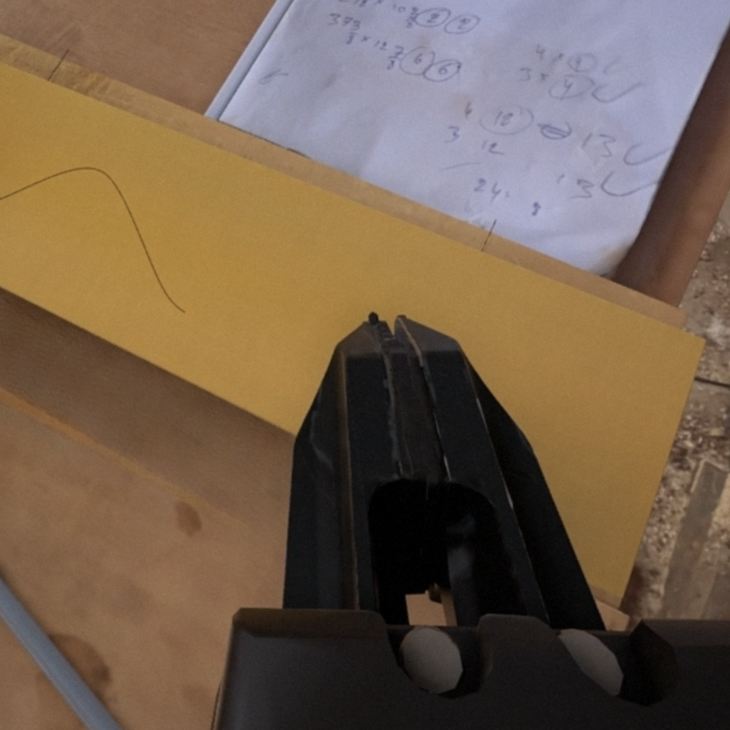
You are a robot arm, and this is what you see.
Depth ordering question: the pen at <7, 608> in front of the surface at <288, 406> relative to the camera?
No
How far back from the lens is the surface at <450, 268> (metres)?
Looks like 0.137 m.
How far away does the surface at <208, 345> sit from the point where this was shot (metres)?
The camera is 0.131 m from the surface at <208, 345>.
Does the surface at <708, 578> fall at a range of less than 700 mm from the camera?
No
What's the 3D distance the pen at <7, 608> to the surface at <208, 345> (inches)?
Estimated: 5.1 in.
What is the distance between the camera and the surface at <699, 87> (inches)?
I'd say 8.1 in.
